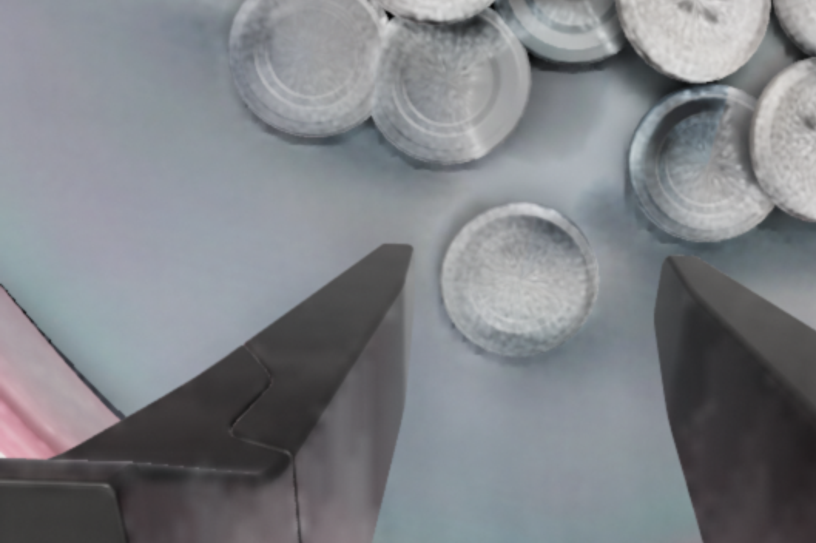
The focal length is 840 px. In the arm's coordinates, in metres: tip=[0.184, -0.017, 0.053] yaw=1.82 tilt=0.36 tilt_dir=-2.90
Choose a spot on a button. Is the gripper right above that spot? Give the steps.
Button: pixel (536, 279)
Spot straight below the gripper: (526, 263)
Offset right in the picture ≈ 0.001 m
Offset up in the picture ≈ -0.002 m
Picture right, in the arm's axes = (cos(yaw), sin(yaw)) = (cos(1.82), sin(1.82)) = (-0.247, 0.969)
Picture up, in the arm's axes = (-sin(yaw), cos(yaw)) = (-0.969, -0.247)
Move = offset right * picture right + offset up * picture up = 0.001 * (-0.247, 0.969) + (-0.002) * (-0.969, -0.247) = (0.002, 0.001) m
Target = tip + move = (0.184, -0.017) + (0.002, 0.001) = (0.186, -0.016) m
Distance to move = sqrt(0.002^2 + 0.001^2) = 0.002 m
Lined up (within 0.02 m)? 0.002 < 0.02, so yes
